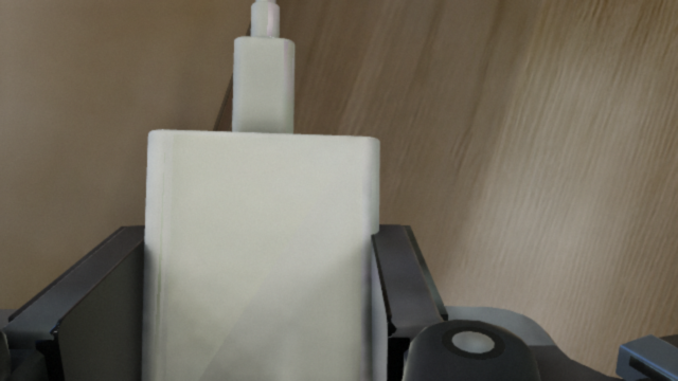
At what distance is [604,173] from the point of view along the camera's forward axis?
0.298 m

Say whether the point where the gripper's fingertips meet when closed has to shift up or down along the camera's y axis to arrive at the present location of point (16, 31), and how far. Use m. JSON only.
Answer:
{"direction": "up", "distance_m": 0.068}

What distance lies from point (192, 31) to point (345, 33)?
0.474ft

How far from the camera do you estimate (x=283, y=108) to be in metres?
0.094

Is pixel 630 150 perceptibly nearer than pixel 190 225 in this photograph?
No

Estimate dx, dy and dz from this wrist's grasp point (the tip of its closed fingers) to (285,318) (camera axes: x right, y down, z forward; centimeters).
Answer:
(0.4, 0.4, -1.5)

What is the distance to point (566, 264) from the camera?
297 mm

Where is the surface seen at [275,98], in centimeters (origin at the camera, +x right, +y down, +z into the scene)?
(-1.1, -1.6, 9.4)

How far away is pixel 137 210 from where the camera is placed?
0.560 ft

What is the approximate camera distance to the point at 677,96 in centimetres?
29.8

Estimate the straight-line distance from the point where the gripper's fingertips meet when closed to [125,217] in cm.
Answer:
9.3

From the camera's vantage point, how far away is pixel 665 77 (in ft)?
0.980

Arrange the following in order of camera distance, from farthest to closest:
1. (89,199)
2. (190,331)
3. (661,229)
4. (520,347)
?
1. (661,229)
2. (89,199)
3. (190,331)
4. (520,347)

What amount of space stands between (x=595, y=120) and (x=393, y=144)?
0.379 feet

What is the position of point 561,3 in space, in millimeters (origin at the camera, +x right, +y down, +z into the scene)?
(127, -107, 300)

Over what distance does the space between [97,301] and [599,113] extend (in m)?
0.298

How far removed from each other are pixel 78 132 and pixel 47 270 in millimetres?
46

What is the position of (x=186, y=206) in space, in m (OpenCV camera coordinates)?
(-0.024, 0.003, 0.082)

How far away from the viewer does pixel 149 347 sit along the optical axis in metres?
0.081

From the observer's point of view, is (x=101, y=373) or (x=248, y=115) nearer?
(x=101, y=373)

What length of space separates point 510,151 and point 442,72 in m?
0.059

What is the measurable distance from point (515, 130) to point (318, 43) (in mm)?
123

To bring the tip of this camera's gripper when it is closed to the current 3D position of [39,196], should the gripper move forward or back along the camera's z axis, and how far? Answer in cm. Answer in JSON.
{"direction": "forward", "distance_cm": 7.4}

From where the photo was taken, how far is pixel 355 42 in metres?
0.301

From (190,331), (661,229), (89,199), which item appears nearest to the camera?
(190,331)

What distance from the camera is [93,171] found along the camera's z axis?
0.171 meters

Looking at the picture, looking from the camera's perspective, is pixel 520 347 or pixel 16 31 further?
pixel 16 31
